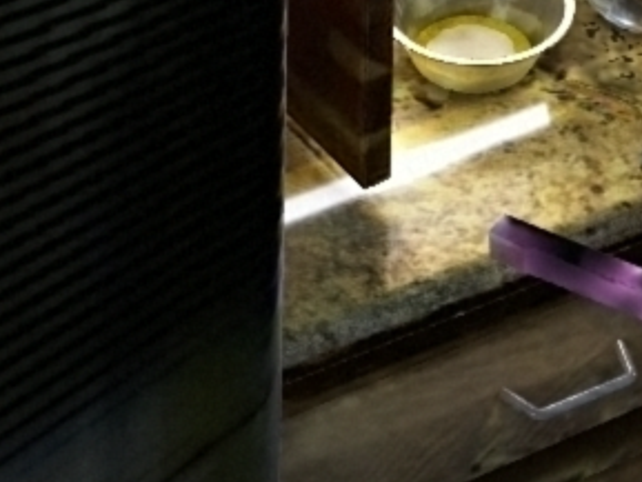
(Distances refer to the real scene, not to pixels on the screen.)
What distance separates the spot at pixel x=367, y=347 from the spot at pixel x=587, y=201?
0.2m

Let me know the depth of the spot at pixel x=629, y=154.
2.4m

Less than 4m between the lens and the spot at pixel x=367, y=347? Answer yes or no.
yes

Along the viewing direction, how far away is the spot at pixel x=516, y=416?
2.4m

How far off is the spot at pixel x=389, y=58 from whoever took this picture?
2.3m

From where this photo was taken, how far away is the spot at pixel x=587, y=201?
2.4m

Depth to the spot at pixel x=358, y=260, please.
2.3m

